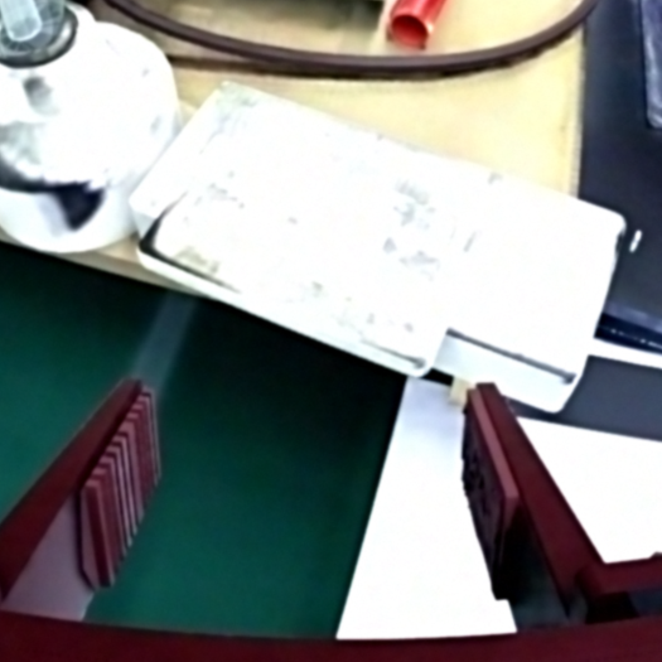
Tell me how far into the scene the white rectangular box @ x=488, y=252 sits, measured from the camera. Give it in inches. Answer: 9.5
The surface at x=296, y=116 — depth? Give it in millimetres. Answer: 269
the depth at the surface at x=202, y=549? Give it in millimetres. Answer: 308
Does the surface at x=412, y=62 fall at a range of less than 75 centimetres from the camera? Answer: Yes.
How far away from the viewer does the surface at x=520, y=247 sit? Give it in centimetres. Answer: 24.2
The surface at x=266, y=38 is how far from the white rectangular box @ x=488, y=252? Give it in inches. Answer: 6.0
